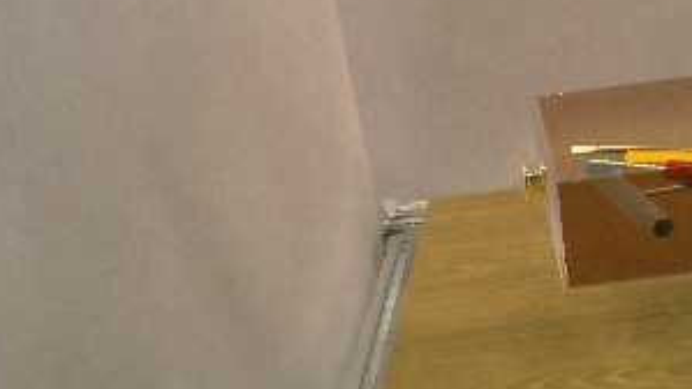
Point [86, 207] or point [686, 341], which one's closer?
Point [86, 207].
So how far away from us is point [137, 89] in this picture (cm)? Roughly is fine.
~42 cm.
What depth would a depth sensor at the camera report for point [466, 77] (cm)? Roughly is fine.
~82 cm.
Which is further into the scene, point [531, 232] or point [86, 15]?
Point [531, 232].
